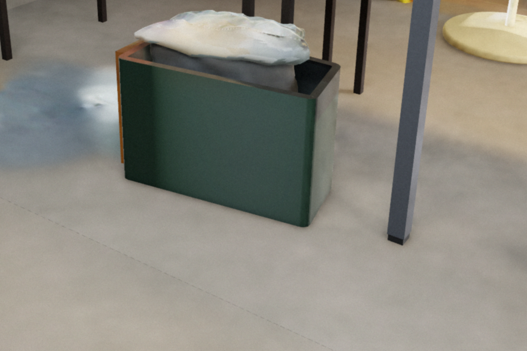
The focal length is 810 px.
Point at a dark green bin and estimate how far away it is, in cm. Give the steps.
Position in the image: (174, 141)
Opposite edges: (121, 125), (334, 144)
Apparent size = sqrt((334 - 121)^2 + (144 - 125)^2) = 214 px
Physical size: about 52.6 cm
Depth = focal length * physical size / apparent size = 810 * 52.6 / 214 = 199.1 cm
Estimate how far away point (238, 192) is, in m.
1.933
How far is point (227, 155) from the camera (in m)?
1.904
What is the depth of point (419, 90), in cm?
167.7
